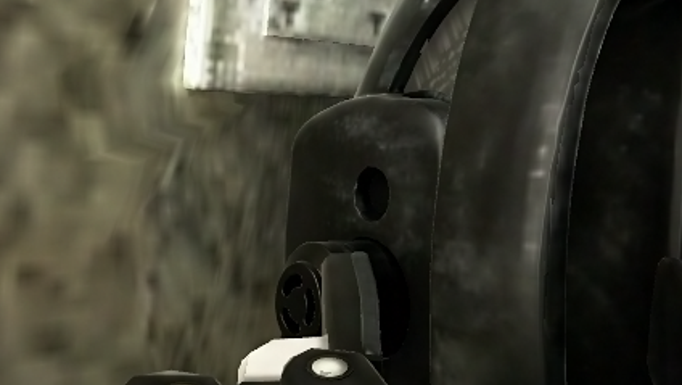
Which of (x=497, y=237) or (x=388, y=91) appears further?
(x=388, y=91)

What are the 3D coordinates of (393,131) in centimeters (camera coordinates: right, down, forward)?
(1.3, -1.6, 24.6)

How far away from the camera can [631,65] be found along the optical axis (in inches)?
7.72

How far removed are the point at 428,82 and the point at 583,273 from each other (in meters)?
0.077

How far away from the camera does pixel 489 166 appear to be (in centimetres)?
17.2

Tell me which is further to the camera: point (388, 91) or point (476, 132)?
point (388, 91)

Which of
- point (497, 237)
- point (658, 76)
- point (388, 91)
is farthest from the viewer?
point (388, 91)

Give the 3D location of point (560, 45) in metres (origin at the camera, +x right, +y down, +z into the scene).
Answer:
(0.039, -0.026, 0.170)

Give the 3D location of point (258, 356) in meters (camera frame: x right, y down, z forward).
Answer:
(-0.011, 0.023, 0.135)

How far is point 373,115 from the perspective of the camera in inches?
9.98

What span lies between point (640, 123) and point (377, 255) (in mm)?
80

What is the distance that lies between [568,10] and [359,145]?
0.094m

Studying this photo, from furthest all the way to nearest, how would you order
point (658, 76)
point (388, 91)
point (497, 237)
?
point (388, 91) → point (658, 76) → point (497, 237)

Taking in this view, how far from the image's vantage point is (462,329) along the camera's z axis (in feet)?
0.573

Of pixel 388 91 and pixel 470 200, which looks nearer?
pixel 470 200

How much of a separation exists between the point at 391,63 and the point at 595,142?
0.261ft

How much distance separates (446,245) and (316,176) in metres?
0.102

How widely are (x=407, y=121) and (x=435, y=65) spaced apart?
0.024 metres

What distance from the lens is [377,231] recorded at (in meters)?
0.250

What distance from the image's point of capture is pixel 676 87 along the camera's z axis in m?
0.189

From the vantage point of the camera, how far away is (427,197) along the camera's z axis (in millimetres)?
235

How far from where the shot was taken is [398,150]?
0.244 metres

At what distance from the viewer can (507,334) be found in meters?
0.167
